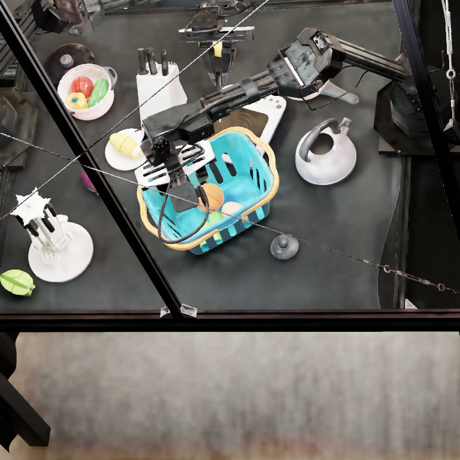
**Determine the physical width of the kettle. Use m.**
Approximately 0.12 metres.

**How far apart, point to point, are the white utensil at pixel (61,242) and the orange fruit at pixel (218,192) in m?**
Approximately 0.33 metres.

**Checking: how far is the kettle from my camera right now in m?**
Approximately 3.18 metres.

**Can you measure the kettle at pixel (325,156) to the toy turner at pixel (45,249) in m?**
Approximately 0.59 metres.

